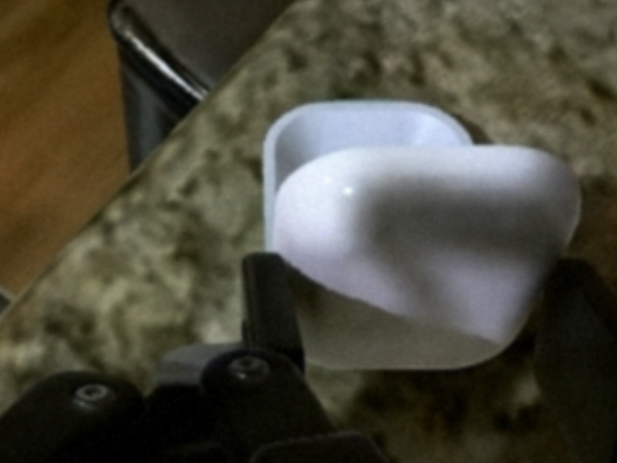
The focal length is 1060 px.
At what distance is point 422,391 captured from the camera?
0.211 metres

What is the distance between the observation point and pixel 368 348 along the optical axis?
0.180 metres

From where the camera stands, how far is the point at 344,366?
18.6cm

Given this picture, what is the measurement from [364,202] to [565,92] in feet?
0.405

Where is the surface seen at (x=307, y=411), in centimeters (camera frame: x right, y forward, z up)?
(0.0, 11.4, -1.9)

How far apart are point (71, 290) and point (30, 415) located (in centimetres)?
10.7

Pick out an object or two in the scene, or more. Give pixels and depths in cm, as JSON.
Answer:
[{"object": "small white container", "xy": [418, 239], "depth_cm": 14.9}]

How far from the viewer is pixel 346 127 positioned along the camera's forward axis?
235mm

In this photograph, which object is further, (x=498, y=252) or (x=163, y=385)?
(x=498, y=252)

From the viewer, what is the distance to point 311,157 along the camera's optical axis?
9.23 inches

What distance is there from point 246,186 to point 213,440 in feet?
0.392

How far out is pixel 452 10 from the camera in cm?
26.6

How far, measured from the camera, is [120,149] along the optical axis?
4.659ft

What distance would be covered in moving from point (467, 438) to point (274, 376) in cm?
9.5

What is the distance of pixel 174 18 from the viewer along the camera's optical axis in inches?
25.91

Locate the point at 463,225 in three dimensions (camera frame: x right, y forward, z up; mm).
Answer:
(21, 148, 1)
